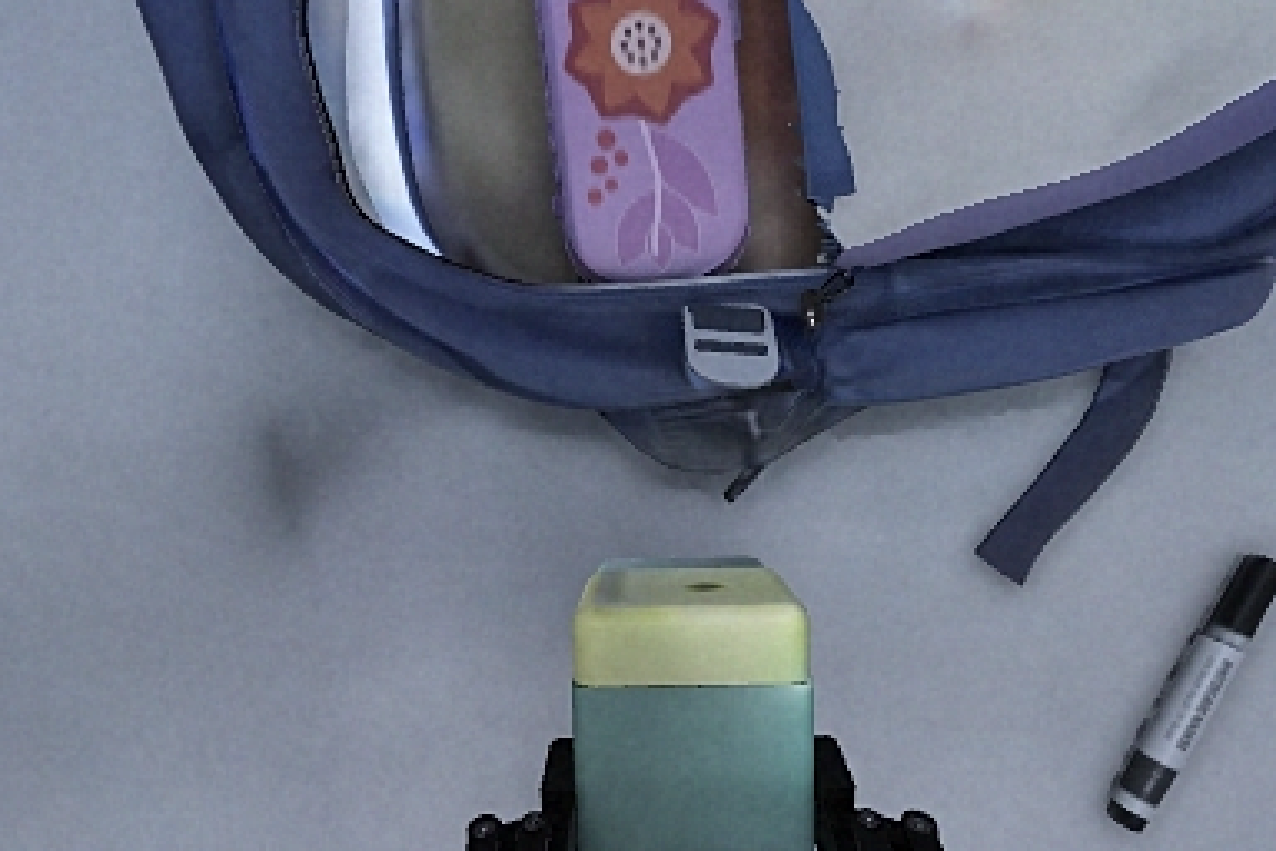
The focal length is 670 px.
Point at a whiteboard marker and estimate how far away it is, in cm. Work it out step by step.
Position in the image: (1177, 709)
Edge pixels: (1122, 824), (1222, 642)
Size in pixels = √((1222 - 1122)² + (824 - 642)²) = 208 px
Actual size ≈ 9.9 cm
Distance from the camera = focal length · actual size / size in pixels = 670 · 9.9 / 208 = 31.9 cm
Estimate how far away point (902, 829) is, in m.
0.139
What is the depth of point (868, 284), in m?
0.244
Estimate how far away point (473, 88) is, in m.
0.303
